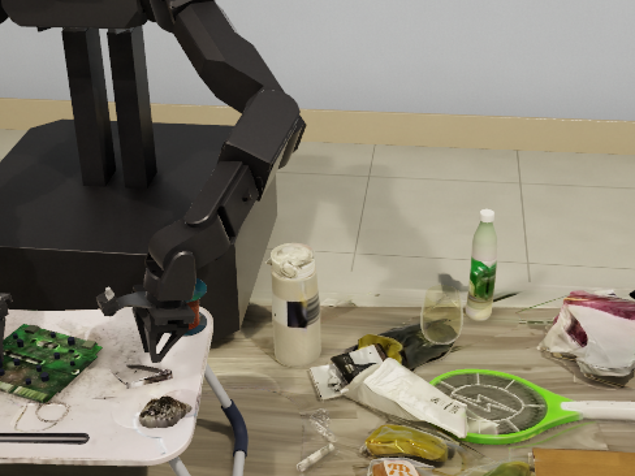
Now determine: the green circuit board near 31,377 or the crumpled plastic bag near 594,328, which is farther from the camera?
the crumpled plastic bag
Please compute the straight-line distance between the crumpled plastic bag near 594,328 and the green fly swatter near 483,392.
0.25m
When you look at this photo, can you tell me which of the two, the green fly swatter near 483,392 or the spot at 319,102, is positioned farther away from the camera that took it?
the spot at 319,102
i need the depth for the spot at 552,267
2.35m
